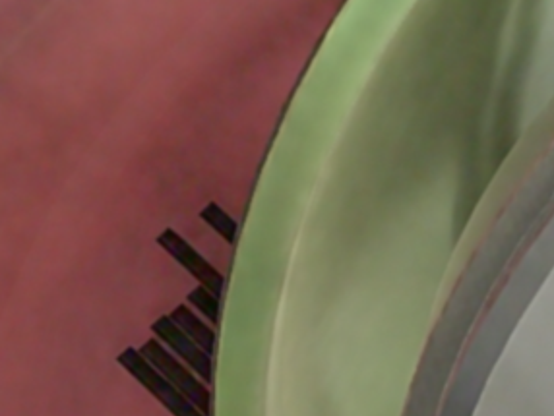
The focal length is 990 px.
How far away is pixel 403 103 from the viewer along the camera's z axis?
0.133 metres

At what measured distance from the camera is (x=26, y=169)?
0.123 metres

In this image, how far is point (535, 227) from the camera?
0.102 metres

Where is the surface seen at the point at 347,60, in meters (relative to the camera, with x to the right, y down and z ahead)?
(0.007, -0.015, 0.101)

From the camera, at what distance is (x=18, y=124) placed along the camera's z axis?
0.105 m

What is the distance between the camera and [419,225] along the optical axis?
0.501 ft

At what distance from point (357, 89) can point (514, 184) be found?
0.021 m

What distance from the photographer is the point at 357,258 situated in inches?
5.68

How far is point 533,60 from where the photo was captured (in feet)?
0.482

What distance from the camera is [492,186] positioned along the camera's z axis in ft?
0.382

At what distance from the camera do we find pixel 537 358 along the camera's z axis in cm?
15.8

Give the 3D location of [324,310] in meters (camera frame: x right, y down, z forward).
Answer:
(0.007, 0.014, 0.141)

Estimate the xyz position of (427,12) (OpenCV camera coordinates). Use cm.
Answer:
(1.9, -2.4, 12.1)
